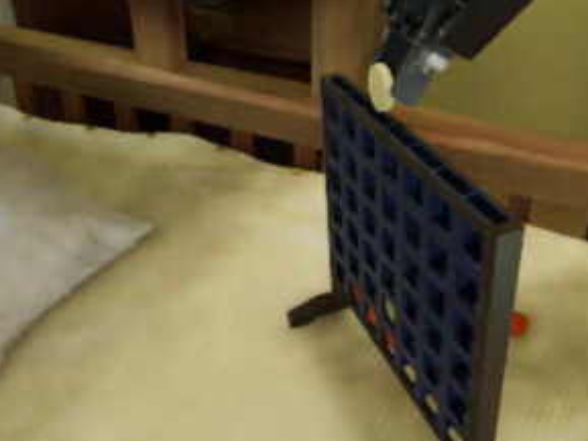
<question>From where this photo was taken, how far away is the yellow chip seen at (381, 70)? Round it.</question>
<answer>18 inches.</answer>
<question>How far is pixel (163, 118) from where the picture was taken? Round it.</question>
<answer>66 inches.</answer>
<question>Of pixel (114, 344) and pixel (310, 263), which one is farther from the camera?</question>
<answer>Pixel (310, 263).</answer>
<question>How far off is pixel (232, 246) from whoever took this picture? Round it.</question>
<answer>29 inches.</answer>
